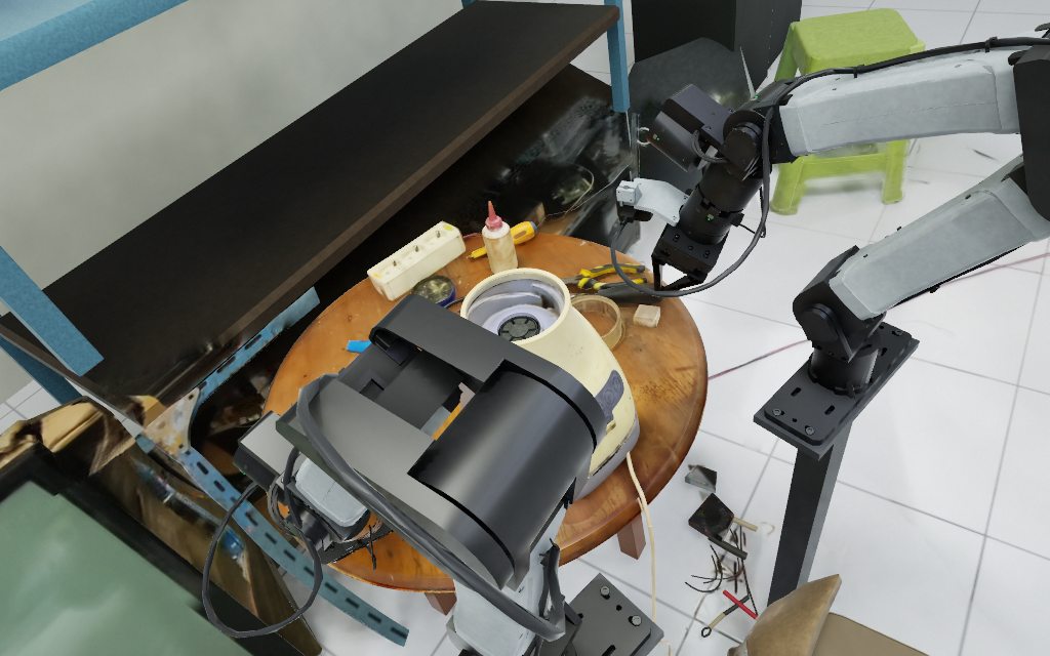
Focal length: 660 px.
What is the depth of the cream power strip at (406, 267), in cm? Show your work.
Physical span: about 16.4 cm
Endpoints: (375, 288), (461, 231)
Apparent span = sqrt((461 - 375)^2 + (288 - 231)^2) = 103 px
Depth = focal length * physical span / apparent span = 660 * 16.4 / 103 = 105.1 cm
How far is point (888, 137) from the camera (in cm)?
52.7
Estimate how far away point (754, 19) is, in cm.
234.0
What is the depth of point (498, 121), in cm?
133.7
